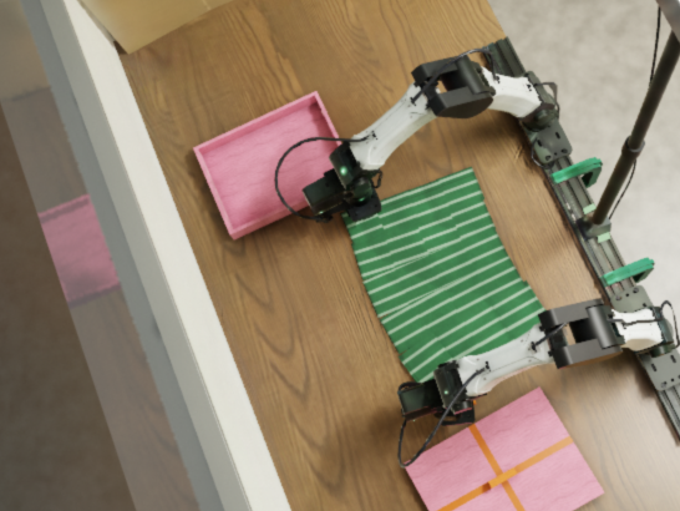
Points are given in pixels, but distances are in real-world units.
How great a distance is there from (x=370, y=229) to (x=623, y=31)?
1.30 m

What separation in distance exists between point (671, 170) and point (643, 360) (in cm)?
106.0

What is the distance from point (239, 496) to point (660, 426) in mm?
838

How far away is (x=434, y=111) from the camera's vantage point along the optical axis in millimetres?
1540

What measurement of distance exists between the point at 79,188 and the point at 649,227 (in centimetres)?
175.2

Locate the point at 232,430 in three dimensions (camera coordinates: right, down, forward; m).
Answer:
(-0.186, 0.303, 1.587)

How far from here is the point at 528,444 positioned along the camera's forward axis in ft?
5.81

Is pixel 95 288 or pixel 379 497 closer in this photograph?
pixel 95 288

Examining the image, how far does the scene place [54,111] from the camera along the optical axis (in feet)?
4.82

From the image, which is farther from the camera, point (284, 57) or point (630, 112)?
point (630, 112)

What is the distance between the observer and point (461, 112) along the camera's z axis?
1.58m

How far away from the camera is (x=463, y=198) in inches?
75.92

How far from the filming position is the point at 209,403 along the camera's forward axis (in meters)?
1.50

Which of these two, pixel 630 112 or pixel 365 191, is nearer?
pixel 365 191

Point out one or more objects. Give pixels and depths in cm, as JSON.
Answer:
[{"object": "lid", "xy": [470, 506], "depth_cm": 175.5}]

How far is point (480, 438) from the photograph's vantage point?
178.6 centimetres

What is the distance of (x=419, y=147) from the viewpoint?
1975 mm

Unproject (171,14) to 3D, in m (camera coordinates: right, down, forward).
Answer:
(-0.377, -0.537, 2.066)
